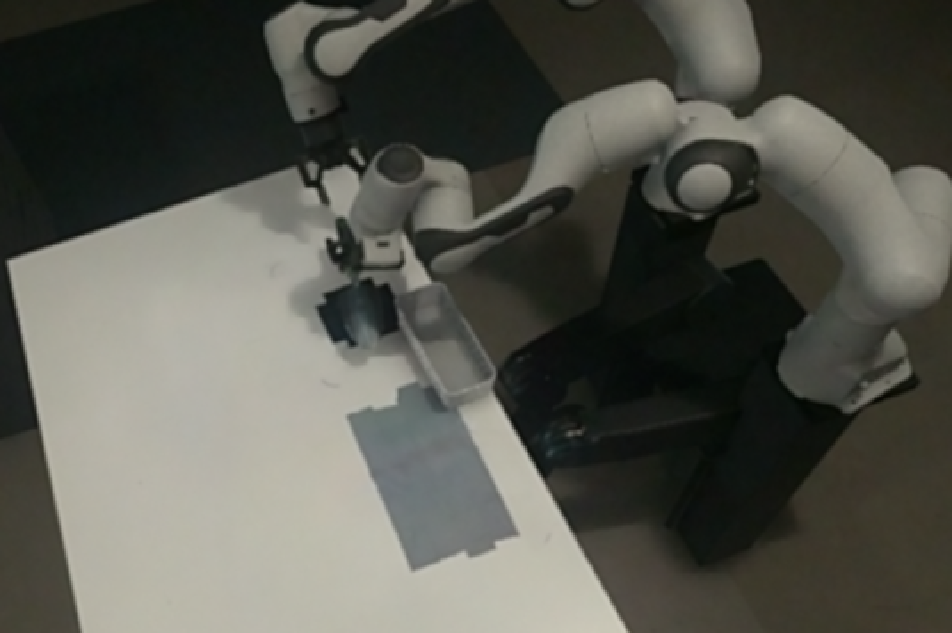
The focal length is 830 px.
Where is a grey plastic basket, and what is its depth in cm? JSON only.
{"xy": [474, 372], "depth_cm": 151.8}
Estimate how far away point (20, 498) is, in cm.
232.9
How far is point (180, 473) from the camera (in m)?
1.459
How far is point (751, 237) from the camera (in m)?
2.613
